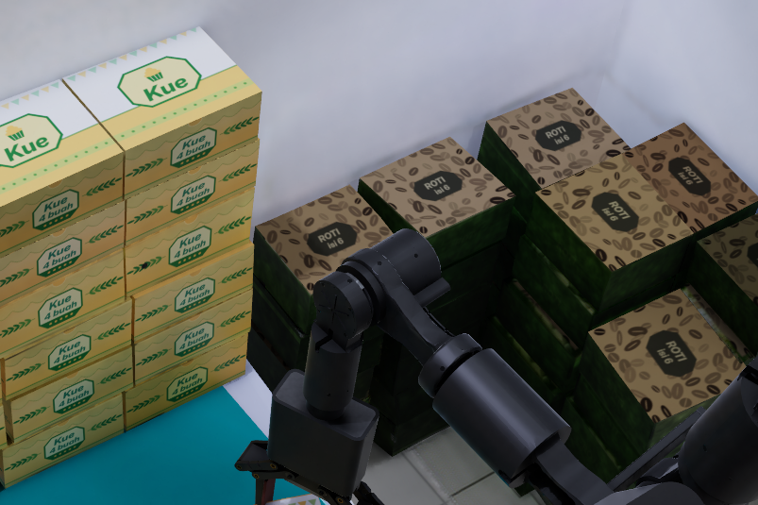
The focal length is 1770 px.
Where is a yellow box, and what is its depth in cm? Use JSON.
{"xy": [188, 119], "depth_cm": 167.0}
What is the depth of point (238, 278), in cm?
185.5
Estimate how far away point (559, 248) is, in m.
2.092
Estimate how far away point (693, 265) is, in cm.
209.6
